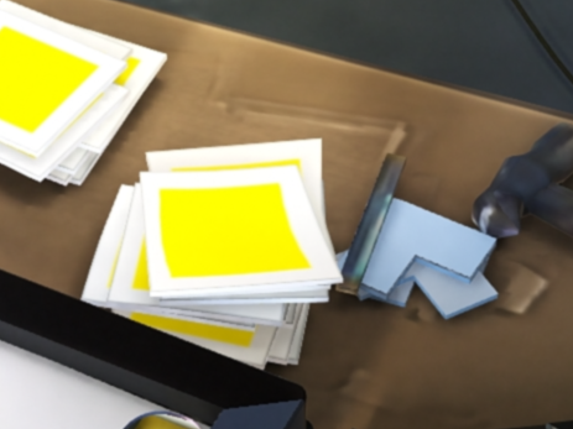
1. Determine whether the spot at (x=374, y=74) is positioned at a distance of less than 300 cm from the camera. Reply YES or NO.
YES
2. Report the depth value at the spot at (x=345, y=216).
143 cm
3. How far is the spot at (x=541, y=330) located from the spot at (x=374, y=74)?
26 cm
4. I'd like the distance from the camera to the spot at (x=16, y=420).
124 cm
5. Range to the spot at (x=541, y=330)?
136 cm
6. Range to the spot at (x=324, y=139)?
148 cm
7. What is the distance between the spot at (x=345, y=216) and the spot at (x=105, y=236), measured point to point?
16 cm
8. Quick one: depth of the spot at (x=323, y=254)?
131 cm
